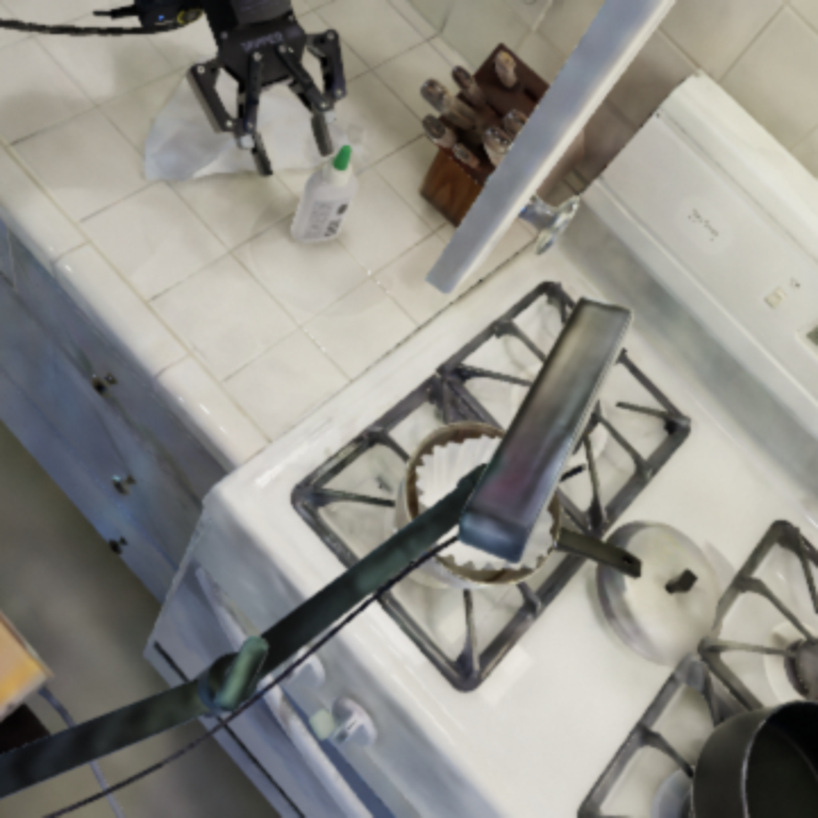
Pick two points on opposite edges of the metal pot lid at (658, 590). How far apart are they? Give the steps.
Real size: about 15.4 cm
Endpoints: (635, 520), (681, 659)
Apparent size = sqrt((681 - 635)^2 + (659 - 520)^2) = 146 px
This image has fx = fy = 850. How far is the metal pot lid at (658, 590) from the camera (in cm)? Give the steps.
Distance = focal length * real size / apparent size = 850 * 15.4 / 146 = 89.7 cm
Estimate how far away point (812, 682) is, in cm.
94.4
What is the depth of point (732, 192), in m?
0.881
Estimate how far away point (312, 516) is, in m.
0.816
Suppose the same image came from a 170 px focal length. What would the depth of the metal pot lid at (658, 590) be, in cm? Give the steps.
Distance = focal length * real size / apparent size = 170 * 15.4 / 146 = 17.9 cm
